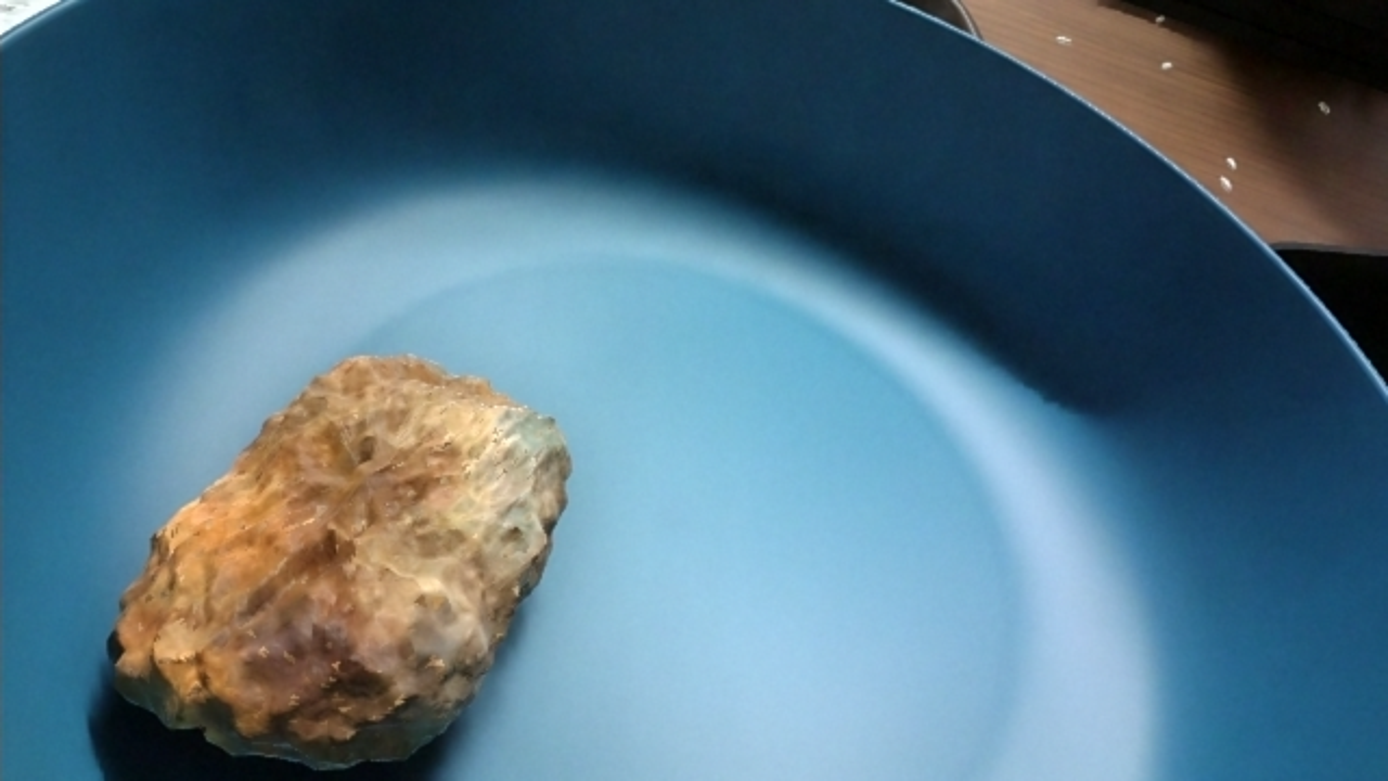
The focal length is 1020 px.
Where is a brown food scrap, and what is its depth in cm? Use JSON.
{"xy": [380, 471], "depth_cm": 12.8}
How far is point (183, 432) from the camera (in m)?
0.148
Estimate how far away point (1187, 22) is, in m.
0.382
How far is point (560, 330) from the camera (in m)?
0.184
